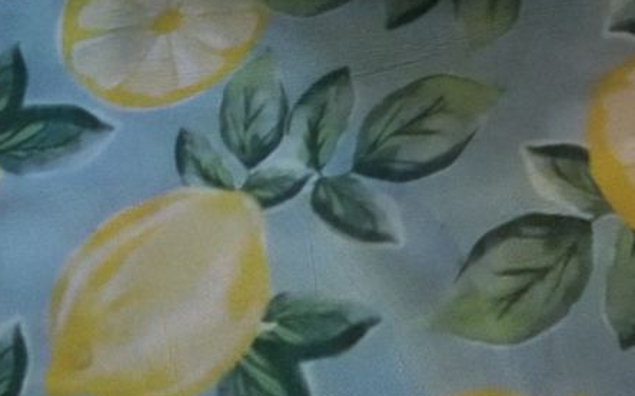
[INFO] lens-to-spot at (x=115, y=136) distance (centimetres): 35
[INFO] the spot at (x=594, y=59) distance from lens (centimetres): 32
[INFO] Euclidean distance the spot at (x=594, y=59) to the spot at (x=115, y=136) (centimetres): 17
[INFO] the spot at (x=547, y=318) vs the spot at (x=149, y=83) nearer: spot at (x=547, y=318)
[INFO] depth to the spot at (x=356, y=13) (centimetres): 34
